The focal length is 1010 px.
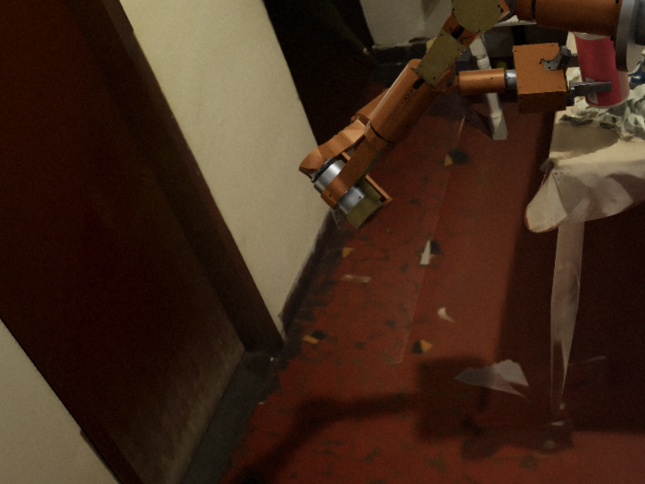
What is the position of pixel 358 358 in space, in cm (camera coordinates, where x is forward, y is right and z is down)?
(275.6, 9.8, 31.8)

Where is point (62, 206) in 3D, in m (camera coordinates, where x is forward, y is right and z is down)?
(2.150, -0.552, -0.075)

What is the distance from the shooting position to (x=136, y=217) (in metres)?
2.385

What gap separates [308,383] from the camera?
274.2 centimetres

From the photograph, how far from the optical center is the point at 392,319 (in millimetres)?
2827

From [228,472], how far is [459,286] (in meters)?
0.822

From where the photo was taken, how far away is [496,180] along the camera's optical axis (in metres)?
3.131

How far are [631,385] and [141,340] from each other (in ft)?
3.890

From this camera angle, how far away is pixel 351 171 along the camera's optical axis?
1595 mm

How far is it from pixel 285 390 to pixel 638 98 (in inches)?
51.44

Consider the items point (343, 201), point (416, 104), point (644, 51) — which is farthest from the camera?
point (644, 51)

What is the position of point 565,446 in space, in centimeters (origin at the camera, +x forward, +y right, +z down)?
(236.0, 57.0, 48.1)

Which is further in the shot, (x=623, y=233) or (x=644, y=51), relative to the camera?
(x=623, y=233)

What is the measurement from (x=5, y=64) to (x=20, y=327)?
518 millimetres

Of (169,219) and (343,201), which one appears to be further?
(169,219)

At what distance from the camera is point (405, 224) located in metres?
3.105

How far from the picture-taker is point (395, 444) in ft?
8.232

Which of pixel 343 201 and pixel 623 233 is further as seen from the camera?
pixel 623 233

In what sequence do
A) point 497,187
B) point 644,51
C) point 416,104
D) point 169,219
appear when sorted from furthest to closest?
1. point 497,187
2. point 169,219
3. point 644,51
4. point 416,104

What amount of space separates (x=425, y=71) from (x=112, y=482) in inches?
47.97

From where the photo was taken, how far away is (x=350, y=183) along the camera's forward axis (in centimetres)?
160.4

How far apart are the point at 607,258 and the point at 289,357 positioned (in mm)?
922

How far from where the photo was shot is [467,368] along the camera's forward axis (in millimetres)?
2618
